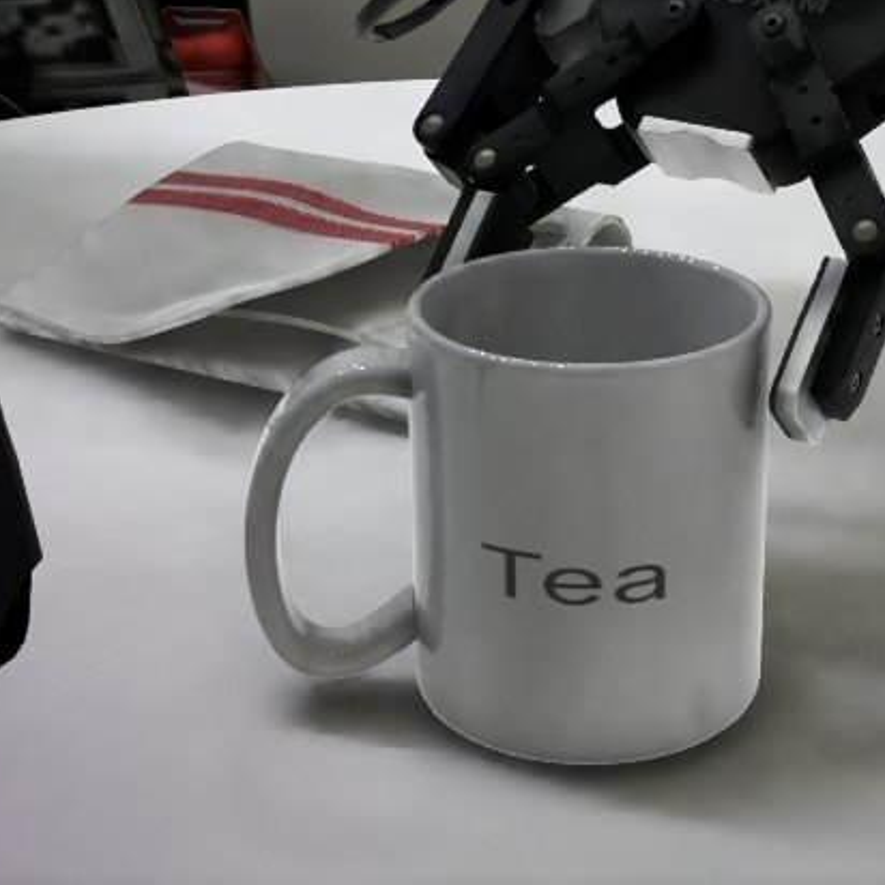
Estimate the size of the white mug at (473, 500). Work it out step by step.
True size ≈ 11.6 cm
Edges: (247, 493), (764, 511)
Size in pixels = √((764 - 247)² + (511 - 493)²) = 517 px
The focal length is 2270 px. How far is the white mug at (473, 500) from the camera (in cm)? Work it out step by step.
Depth = focal length × true size / size in pixels = 2270 × 11.6 / 517 = 50.9 cm
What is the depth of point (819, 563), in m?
0.60
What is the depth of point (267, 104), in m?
1.05
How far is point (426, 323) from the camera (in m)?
0.49
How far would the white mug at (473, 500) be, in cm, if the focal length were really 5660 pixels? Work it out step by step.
Depth = focal length × true size / size in pixels = 5660 × 11.6 / 517 = 127.0 cm
